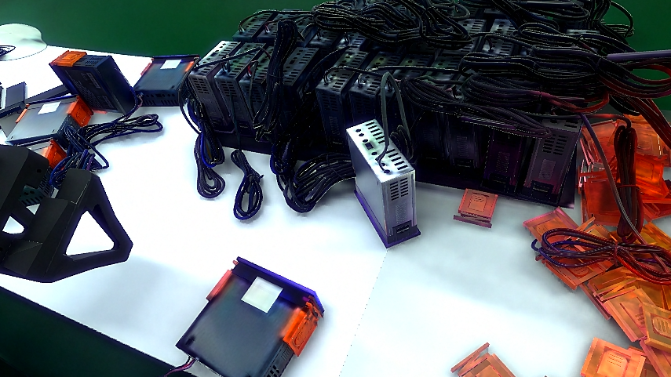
The direct distance between the surface at (509, 244) and the black controller at pixel (263, 307) works out to 20.5 cm.
The distance between the lens and the black controller at pixel (263, 307) is 30.0 cm.
In this image, the depth of the surface at (656, 230) is roughly 31.2 cm.
